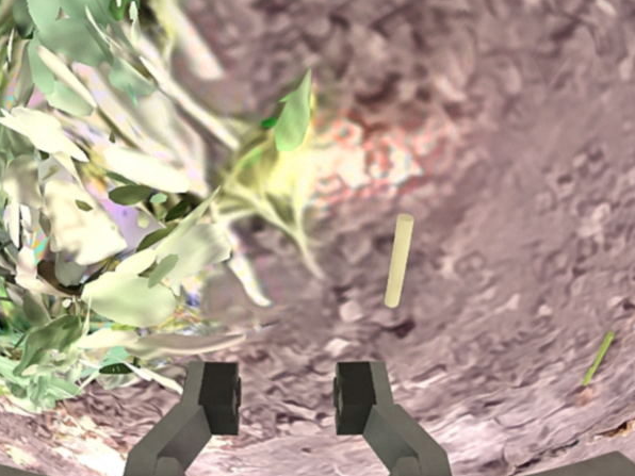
### Distance from the end of the fingers to the green leaf at column 6, row 371, please. Answer in m.
Distance is 0.198 m.

### Sideways move to line up with the surface at column 90, row 262, please. Answer in m.
For the surface at column 90, row 262: 0.091 m to the left.

### Could you estimate how far the surface at column 292, row 101 is from the fingertips of the gripper, in m?
It measures 0.118 m.

### How far must the jaws travel forward to reach the level of the surface at column 90, row 262, in m?
Approximately 0.058 m.

